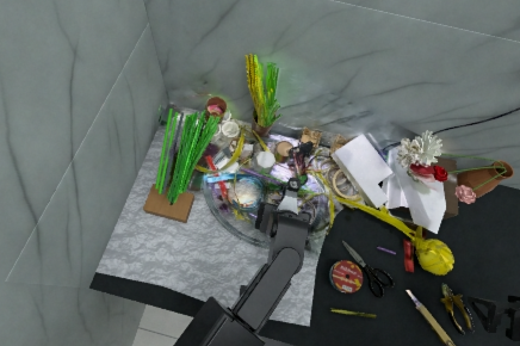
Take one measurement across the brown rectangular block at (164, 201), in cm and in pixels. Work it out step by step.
Physical size: about 12.2 cm
Opposite edges: (147, 197), (190, 208)
Apparent size = sqrt((190 - 147)^2 + (208 - 197)^2) = 44 px
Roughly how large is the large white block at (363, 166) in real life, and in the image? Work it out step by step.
Physical size: about 19.0 cm
Opposite edges: (347, 144), (388, 199)
Apparent size = sqrt((388 - 347)^2 + (199 - 144)^2) = 69 px
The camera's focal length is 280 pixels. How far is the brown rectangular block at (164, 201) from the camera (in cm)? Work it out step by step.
Depth = focal length * physical size / apparent size = 280 * 12.2 / 44 = 77.6 cm
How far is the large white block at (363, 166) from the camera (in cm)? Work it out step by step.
Depth = focal length * physical size / apparent size = 280 * 19.0 / 69 = 77.1 cm
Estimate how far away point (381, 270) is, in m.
0.752
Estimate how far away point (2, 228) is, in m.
0.398
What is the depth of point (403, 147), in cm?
67.6
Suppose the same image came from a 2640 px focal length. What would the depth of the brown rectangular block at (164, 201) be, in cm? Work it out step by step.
Depth = focal length * physical size / apparent size = 2640 * 12.2 / 44 = 732.0 cm
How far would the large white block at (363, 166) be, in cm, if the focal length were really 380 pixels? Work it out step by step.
Depth = focal length * physical size / apparent size = 380 * 19.0 / 69 = 104.6 cm
